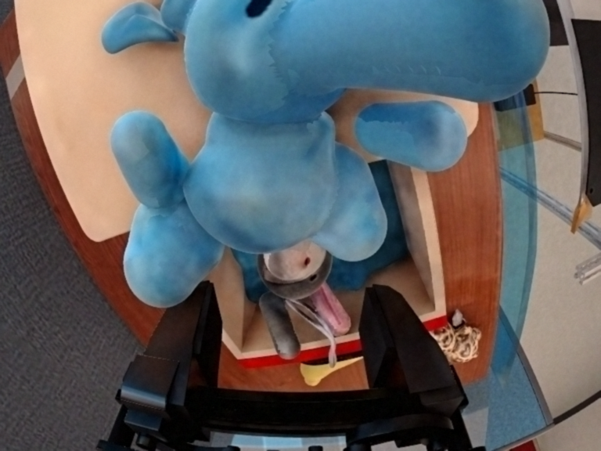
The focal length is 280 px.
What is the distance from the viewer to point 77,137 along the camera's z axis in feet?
0.25

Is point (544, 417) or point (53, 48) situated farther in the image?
point (544, 417)

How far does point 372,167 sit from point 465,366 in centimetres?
28.0

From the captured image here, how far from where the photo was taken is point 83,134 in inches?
3.02

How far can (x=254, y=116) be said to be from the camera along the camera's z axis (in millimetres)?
43

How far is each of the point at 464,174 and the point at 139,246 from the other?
0.19m

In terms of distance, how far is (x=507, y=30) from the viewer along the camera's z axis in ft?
0.04

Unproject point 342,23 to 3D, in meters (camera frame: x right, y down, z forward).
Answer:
(0.004, -0.020, 0.023)

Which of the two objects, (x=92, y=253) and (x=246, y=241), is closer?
(x=246, y=241)

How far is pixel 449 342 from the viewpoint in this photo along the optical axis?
212mm

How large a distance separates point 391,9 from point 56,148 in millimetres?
121

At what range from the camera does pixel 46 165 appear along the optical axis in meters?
0.19

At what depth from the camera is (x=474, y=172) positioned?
0.17 metres

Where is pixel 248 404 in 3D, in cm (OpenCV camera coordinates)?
(-1.4, 4.8, 6.5)

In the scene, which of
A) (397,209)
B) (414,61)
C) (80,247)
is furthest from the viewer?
(80,247)

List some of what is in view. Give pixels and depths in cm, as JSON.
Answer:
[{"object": "blue elephant plush", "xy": [265, 47], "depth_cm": 3.3}, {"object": "grey plush toy", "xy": [304, 262], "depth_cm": 9.9}]

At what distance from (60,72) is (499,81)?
12.2 centimetres

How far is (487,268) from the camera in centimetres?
20.5
